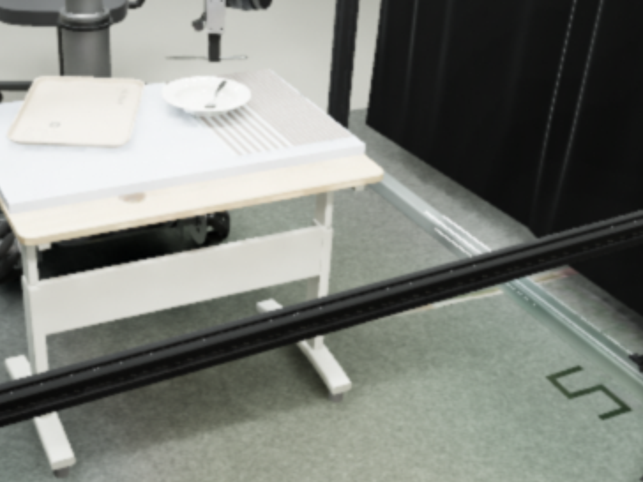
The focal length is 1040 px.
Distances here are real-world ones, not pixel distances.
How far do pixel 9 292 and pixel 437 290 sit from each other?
170.7cm

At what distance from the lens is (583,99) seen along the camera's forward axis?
2877 millimetres

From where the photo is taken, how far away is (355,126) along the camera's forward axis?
161.58 inches

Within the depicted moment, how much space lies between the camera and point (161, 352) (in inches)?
53.70

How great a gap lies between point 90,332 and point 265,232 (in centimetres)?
75.6

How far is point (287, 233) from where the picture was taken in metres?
2.431

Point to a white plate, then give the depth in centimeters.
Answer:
[226, 97], 249.2 centimeters

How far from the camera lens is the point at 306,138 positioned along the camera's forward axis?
7.711 ft

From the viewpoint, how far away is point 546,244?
1695 mm

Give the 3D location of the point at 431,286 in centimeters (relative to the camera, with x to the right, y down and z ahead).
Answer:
(16.4, 6.9, 156.0)

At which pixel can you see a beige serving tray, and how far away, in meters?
(106, 108), 2.421 meters

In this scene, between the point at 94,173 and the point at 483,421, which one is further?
the point at 483,421

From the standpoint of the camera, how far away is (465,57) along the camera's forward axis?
10.883ft

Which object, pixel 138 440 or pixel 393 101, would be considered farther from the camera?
pixel 393 101

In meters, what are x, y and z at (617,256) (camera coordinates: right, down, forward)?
(0.806, 0.045, 2.891)

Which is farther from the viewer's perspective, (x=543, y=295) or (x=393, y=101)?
(x=393, y=101)

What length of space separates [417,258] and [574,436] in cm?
87.3

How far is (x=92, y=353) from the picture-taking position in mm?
2697

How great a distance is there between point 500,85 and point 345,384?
3.846ft
